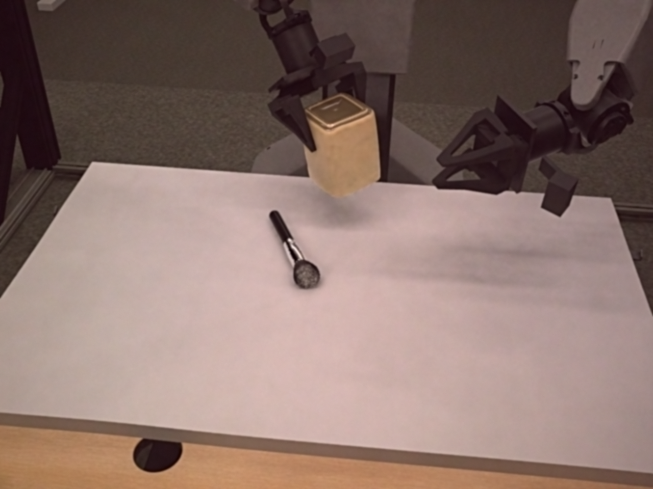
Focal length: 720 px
Looking through the camera, the spot at 16,152 is about 7.8 feet away.
Seen from the camera, the cream yellow square cup at pixel 355,124 lies at a depth of 3.0 feet.
The cream yellow square cup at pixel 355,124 and the spot at 114,156 sit about 5.4 feet from each other.
The estimated depth of the spot at 477,196 from the camera is 3.6 feet.
The spot at 114,156 is at a depth of 7.8 feet.
The photo places the spot at 178,167 at a depth of 7.6 feet.
The spot at 269,133 and the spot at 387,242 sit about 5.2 feet from each other.
